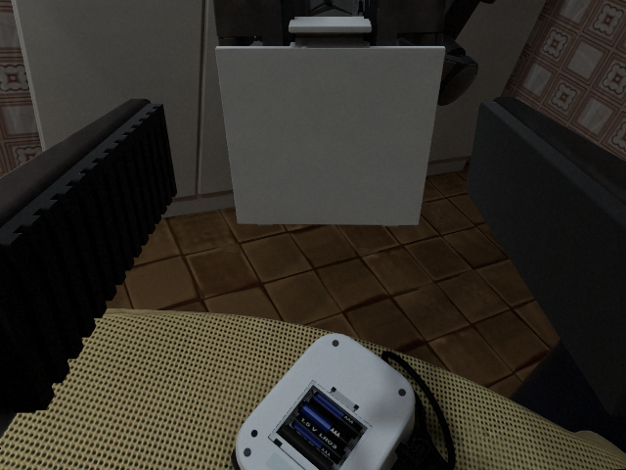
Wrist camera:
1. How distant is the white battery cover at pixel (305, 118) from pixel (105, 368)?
About 35.6 cm.
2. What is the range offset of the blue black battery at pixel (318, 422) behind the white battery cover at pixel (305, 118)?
About 23.0 cm.
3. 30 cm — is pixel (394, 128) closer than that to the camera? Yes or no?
Yes.
